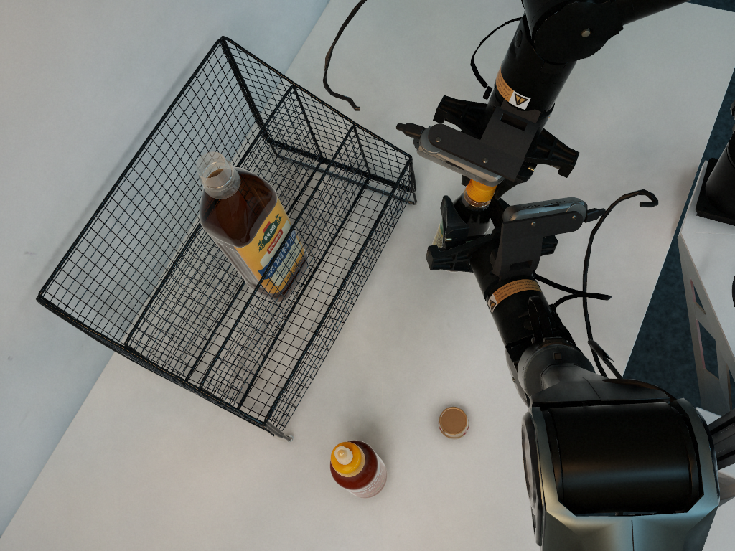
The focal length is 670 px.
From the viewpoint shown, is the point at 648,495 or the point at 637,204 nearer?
the point at 648,495

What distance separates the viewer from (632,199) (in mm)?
873

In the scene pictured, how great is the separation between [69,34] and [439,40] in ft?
1.838

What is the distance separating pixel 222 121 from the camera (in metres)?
0.933

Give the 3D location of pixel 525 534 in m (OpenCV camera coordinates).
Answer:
(0.171, 0.282, 0.732)

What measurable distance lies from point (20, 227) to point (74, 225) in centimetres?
7.2

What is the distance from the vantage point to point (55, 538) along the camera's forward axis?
802 millimetres

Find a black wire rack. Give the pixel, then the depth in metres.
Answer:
(47, 304), 0.657 metres

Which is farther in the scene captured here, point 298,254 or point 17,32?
point 298,254

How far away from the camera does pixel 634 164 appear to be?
2.929ft

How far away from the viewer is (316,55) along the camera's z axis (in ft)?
3.431

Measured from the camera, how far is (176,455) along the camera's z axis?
0.822m

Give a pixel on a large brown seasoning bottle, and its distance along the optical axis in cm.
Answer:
(245, 209), 66.3 cm

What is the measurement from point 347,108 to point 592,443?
0.730 meters

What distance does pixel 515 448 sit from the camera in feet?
2.525

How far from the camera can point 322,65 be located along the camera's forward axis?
3.398 ft

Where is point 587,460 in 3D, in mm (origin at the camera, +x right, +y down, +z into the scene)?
(119, 100, 364)

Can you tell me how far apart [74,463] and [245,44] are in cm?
58.7

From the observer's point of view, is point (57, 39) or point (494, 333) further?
point (494, 333)
